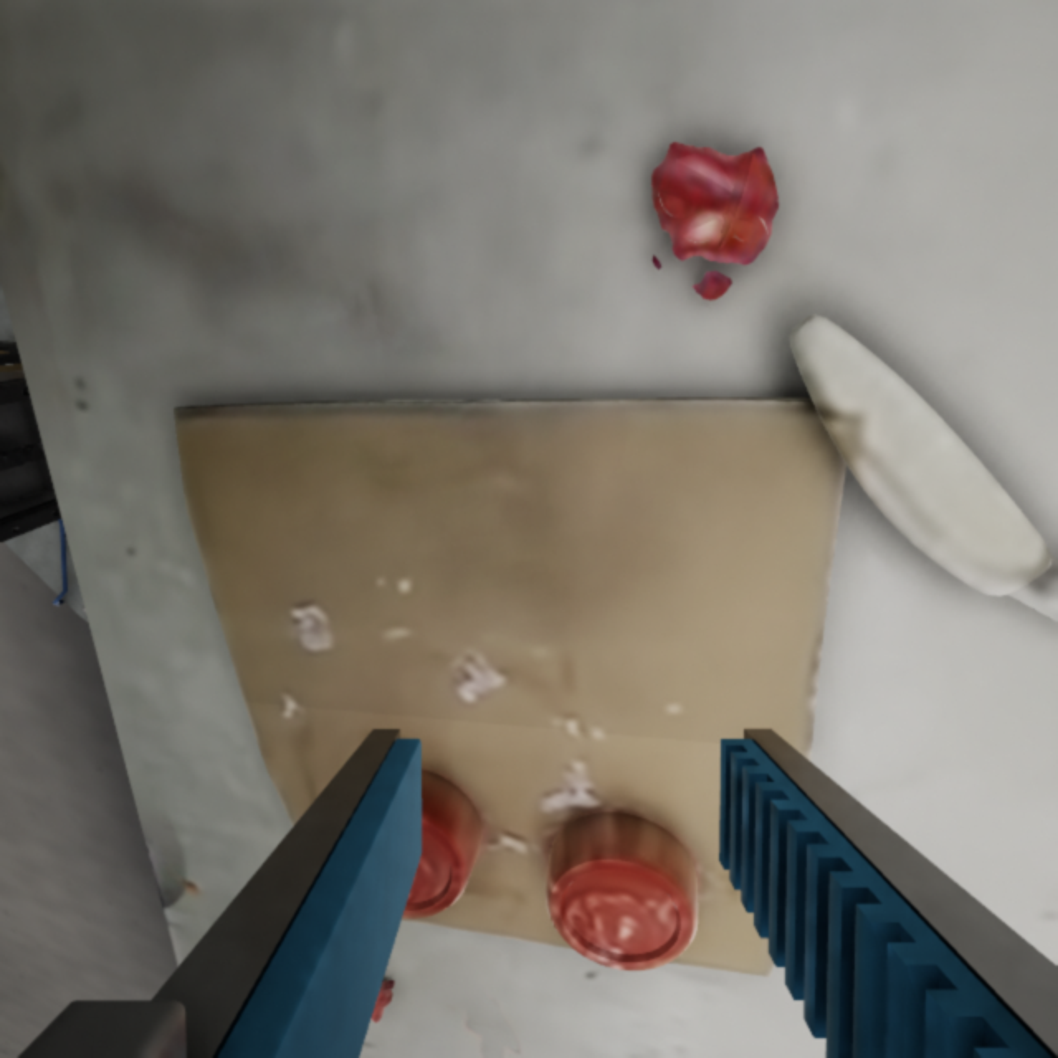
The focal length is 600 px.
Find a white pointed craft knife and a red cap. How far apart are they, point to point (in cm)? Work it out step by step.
White pointed craft knife: at (865, 404), depth ≈ 10.3 cm
Red cap: at (602, 901), depth ≈ 15.5 cm
Gap across the image ≈ 12.3 cm
Depth gap = 15.5 − 10.3 = 5.2 cm
Distance = √(gap across the image² + depth gap²) = √(12.3² + 5.2²) = 13.4 cm
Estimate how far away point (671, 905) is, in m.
0.150
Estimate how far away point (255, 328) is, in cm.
13.3
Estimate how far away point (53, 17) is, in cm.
11.8
